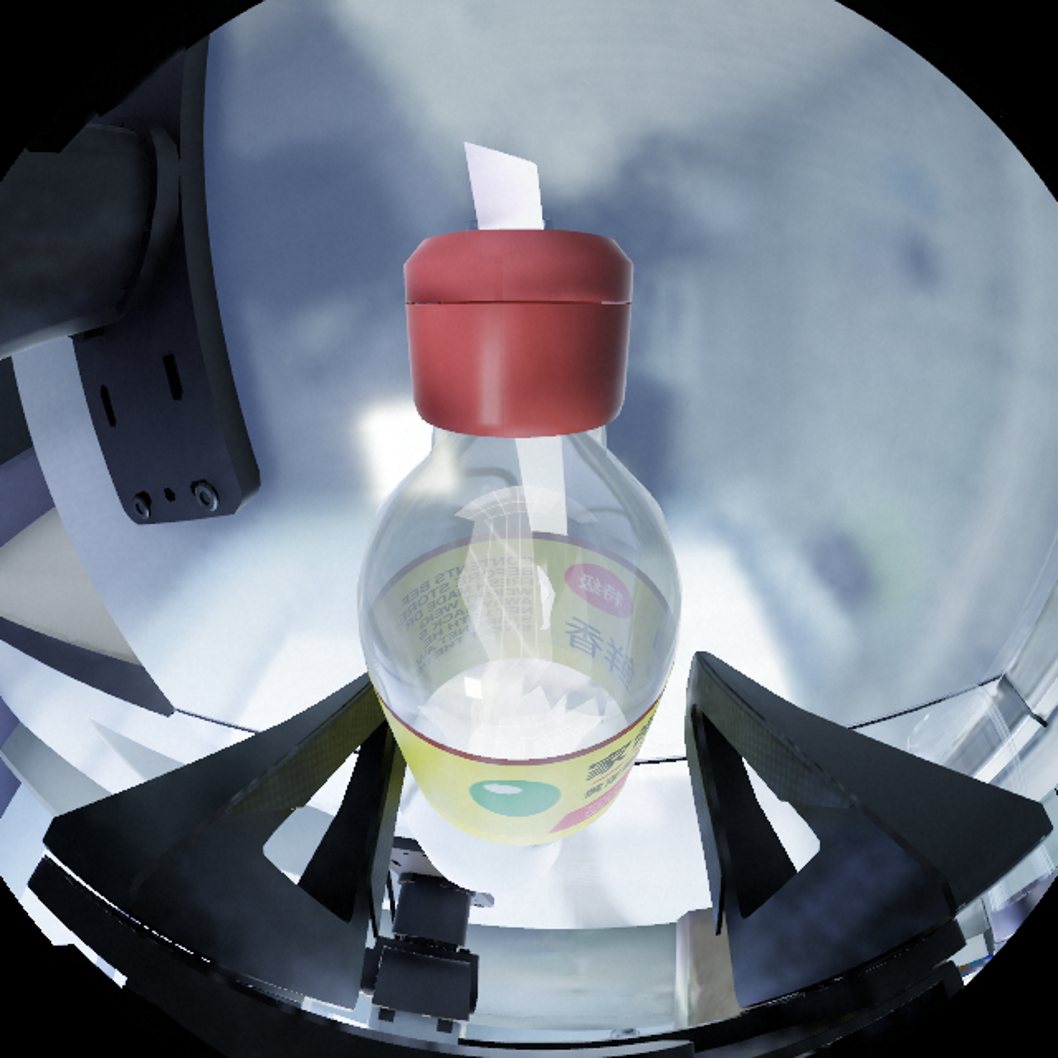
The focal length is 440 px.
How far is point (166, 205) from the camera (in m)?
0.059
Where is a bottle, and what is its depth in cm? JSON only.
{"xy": [533, 685], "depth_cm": 5.1}
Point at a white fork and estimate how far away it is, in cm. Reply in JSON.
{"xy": [514, 200], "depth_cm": 7.3}
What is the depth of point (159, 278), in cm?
7.3
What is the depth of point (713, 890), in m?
0.061
